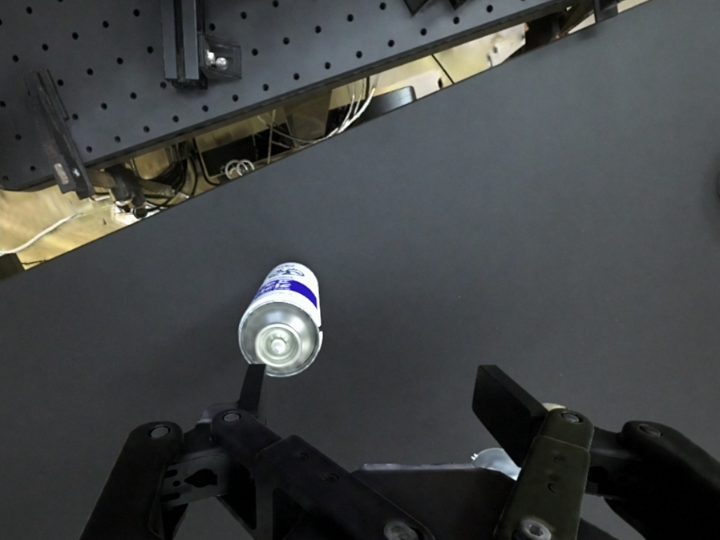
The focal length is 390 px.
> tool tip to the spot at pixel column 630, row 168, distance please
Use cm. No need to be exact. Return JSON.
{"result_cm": 42}
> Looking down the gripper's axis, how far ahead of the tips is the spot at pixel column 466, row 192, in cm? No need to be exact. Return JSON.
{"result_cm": 26}
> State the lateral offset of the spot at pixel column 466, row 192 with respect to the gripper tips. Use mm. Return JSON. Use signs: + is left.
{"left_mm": -150}
